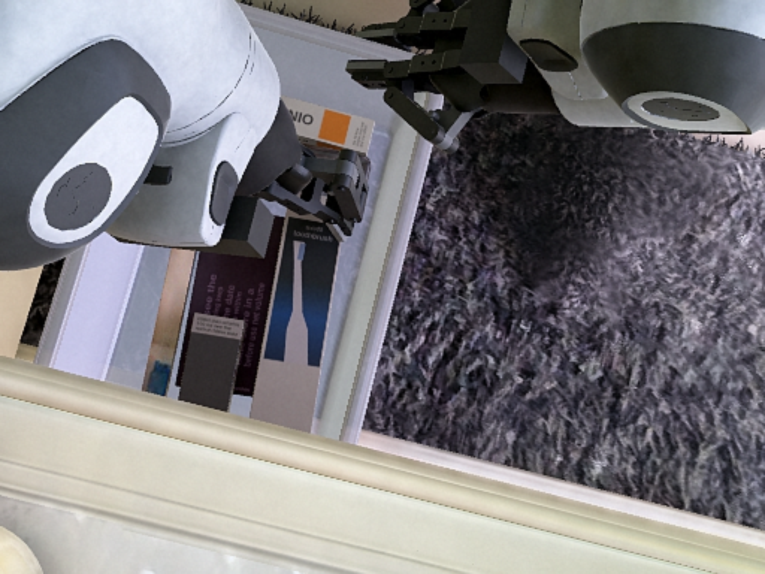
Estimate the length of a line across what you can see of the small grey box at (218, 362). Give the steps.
Actual span ≈ 3.8 cm
Edge pixels: (185, 357), (237, 366)
Apparent span = √((237 − 185)² + (366 − 357)²) = 53 px
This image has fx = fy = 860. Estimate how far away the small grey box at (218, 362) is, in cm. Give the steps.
Distance from the camera = focal length × actual span ÷ apparent span = 860 × 3.8 ÷ 53 = 61.7 cm
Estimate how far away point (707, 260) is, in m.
0.797
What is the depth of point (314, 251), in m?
0.630
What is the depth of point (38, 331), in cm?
72.3
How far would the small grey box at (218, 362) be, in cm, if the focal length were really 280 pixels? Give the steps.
Distance from the camera = focal length × actual span ÷ apparent span = 280 × 3.8 ÷ 53 = 20.1 cm
